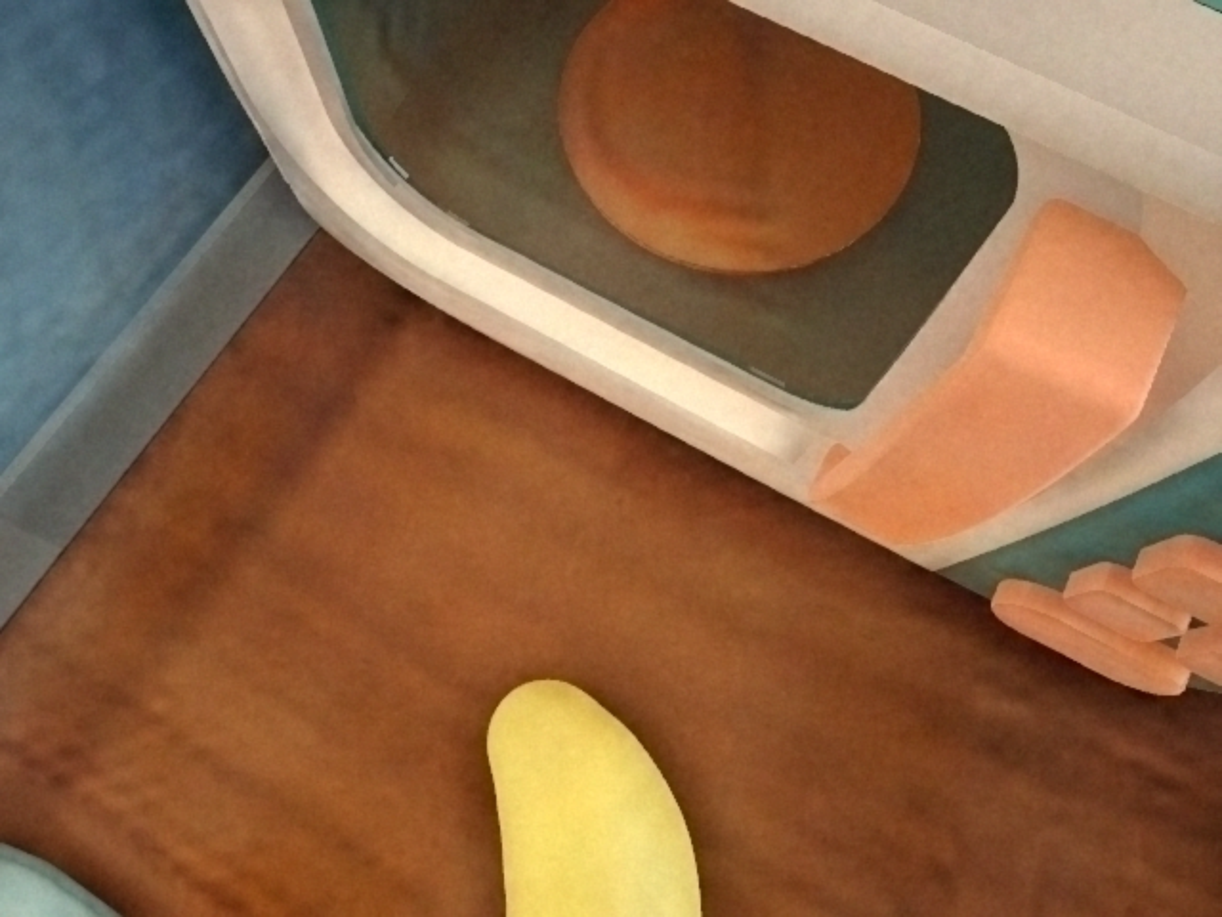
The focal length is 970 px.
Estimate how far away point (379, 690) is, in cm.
20.7
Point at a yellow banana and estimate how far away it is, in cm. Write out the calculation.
Location: (550, 780)
Opposite edges: (498, 812), (671, 792)
Size in the image = sqrt((671 - 498)**2 + (812 - 792)**2) = 174 px
True size ~ 3.3 cm
Distance = focal length * true size / size in the image = 970 * 3.3 / 174 = 18.4 cm
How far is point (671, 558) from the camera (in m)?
0.22
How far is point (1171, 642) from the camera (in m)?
0.17
